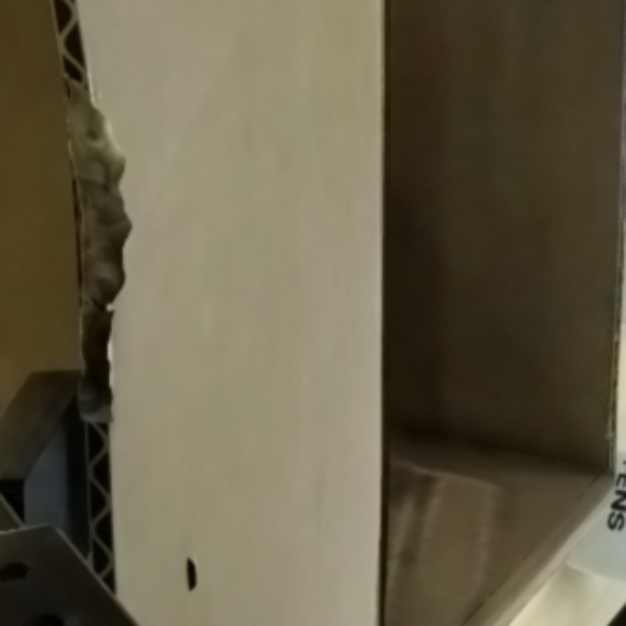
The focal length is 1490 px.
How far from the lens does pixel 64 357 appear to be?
1.096 feet

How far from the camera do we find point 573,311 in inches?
17.26

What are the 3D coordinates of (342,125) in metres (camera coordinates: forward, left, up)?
(0.253, -0.005, 0.032)

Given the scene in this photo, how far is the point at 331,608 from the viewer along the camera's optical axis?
26.7cm

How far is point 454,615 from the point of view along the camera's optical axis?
362mm

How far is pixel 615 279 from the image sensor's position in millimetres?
429

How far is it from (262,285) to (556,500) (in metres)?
0.234

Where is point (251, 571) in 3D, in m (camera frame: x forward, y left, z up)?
(0.215, 0.009, -0.036)

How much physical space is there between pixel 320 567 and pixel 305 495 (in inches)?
0.78

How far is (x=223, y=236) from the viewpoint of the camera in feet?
0.638

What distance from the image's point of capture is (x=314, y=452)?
24.7 centimetres

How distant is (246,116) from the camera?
20.0cm

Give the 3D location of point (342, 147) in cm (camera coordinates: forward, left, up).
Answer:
(25.4, -0.5, 2.8)

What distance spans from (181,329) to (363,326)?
3.91 inches

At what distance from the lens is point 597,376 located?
1.442ft
